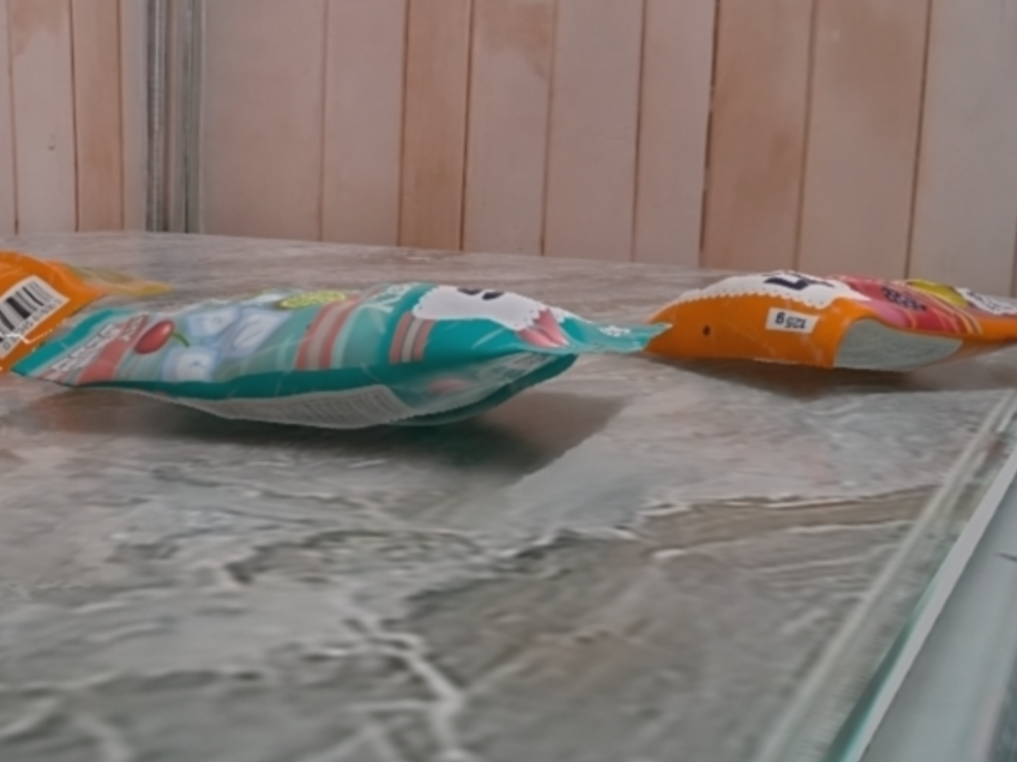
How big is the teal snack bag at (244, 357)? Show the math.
Physical span: about 17.1 cm
Edges: (15, 363), (642, 348)
Span in the image = sqrt((642 - 15)^2 + (363 - 348)^2) = 627 px
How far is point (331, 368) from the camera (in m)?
0.347
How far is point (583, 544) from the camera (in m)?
0.283
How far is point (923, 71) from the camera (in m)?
0.905
